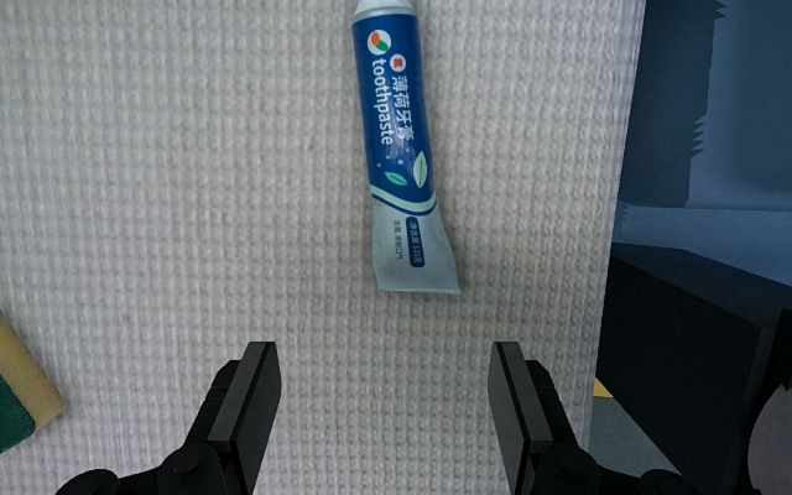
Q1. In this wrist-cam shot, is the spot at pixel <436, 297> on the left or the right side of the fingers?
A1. Right, that's it.

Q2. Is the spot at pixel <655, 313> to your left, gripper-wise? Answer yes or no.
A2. no

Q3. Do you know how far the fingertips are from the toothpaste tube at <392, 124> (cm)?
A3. 14.9 centimetres away.

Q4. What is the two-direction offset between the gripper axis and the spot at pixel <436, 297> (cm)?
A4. Go 2.9 centimetres right and 7.4 centimetres down.

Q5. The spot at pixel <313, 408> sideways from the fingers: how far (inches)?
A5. Probably 2.0 inches left.

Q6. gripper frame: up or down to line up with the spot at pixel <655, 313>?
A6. Shift down.

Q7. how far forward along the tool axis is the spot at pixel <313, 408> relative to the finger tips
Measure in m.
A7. Approx. 0.123 metres.

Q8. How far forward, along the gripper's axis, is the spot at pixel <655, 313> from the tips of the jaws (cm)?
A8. 25.2 centimetres from the fingertips.

